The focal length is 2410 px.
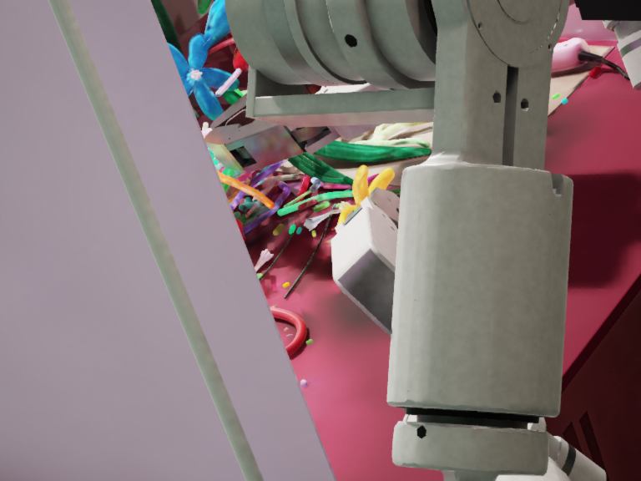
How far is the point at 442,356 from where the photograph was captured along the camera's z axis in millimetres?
1256

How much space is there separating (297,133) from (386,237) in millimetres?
336

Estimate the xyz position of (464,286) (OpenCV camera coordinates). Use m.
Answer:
(0.075, 0.024, 1.256)

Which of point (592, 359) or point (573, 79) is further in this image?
point (573, 79)

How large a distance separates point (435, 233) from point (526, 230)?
0.048 m

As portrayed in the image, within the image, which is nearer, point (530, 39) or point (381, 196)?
point (530, 39)

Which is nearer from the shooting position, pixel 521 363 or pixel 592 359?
pixel 521 363

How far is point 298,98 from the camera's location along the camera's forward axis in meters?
1.371

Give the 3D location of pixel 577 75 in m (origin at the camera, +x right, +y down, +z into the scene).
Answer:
(0.248, -0.159, 2.329)

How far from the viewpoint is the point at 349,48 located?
4.346 feet

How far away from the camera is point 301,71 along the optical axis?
1.373 meters

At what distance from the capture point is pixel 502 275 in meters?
1.256

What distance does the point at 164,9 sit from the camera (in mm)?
2508

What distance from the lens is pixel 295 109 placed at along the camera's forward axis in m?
1.372

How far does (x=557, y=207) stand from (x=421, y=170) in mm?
75

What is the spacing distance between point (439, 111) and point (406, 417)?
37.1 cm

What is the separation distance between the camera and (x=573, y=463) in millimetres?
1583
